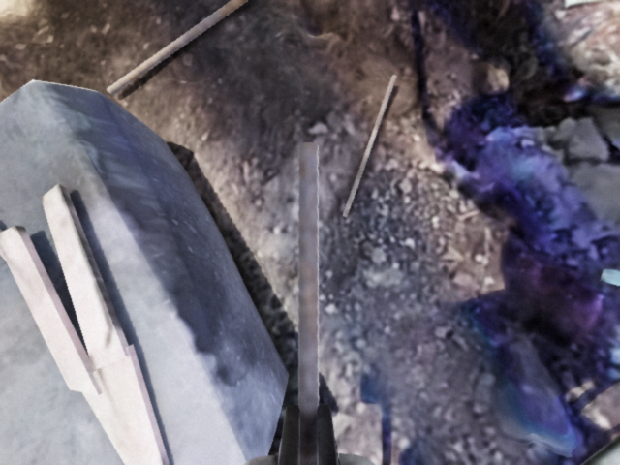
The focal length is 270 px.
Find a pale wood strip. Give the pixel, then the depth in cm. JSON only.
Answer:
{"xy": [123, 390], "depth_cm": 14.4}

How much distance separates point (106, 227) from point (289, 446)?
0.153 m

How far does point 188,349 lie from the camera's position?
0.153 m

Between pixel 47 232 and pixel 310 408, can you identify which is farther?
pixel 47 232

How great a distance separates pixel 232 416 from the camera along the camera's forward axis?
0.150 meters

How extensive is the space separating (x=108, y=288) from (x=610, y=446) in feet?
1.080

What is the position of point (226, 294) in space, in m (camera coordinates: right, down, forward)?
(-0.065, 0.048, 0.211)

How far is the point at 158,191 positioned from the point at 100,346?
0.107 metres

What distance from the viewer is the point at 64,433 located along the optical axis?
15.0 centimetres

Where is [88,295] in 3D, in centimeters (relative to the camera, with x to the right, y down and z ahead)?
(-12.1, 3.5, 14.8)

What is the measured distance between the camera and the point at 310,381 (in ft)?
0.364

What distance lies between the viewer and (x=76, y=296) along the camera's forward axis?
0.148 meters

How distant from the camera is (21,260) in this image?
0.149 m

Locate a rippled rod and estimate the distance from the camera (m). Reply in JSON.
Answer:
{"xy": [307, 381], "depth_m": 0.111}

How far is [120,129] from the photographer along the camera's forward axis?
0.673ft

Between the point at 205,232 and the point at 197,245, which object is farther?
the point at 205,232

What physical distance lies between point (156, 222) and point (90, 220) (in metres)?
0.034

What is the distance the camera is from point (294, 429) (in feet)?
0.328
